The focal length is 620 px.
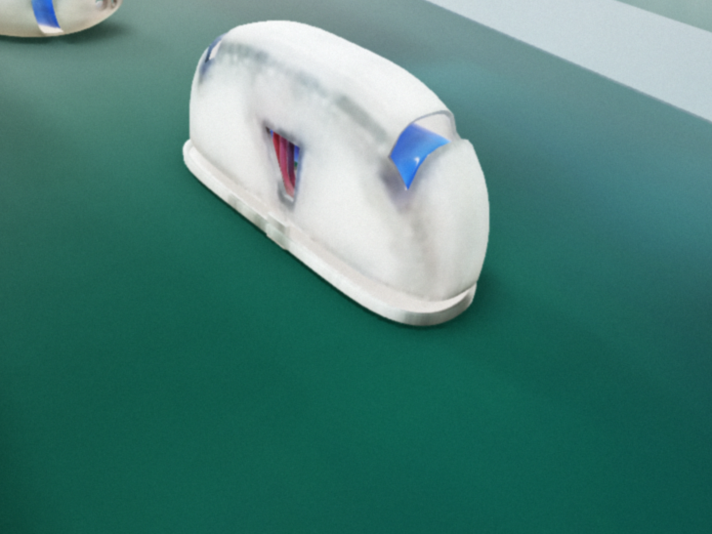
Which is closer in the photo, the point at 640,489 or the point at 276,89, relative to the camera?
the point at 640,489

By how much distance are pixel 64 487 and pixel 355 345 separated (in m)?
0.06

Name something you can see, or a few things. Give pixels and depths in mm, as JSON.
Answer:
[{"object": "white shell", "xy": [379, 155], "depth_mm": 123}]

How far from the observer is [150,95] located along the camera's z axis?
21.5 cm

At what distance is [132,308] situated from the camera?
130 mm

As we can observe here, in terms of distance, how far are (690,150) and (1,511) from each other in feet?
0.77

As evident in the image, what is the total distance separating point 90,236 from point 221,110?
0.145 ft

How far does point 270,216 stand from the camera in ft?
0.50

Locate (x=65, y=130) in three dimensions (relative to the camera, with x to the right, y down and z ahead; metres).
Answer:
(-0.088, -0.041, 0.188)

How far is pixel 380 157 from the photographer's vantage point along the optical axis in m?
0.12

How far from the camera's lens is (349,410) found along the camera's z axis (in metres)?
0.12

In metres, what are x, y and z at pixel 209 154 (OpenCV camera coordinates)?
(-0.039, -0.030, 0.167)

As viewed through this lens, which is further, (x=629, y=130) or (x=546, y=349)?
(x=629, y=130)

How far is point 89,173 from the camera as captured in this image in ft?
0.56

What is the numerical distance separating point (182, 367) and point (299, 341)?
0.078ft

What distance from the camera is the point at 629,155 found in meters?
0.22

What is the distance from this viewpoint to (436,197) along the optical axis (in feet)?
0.40
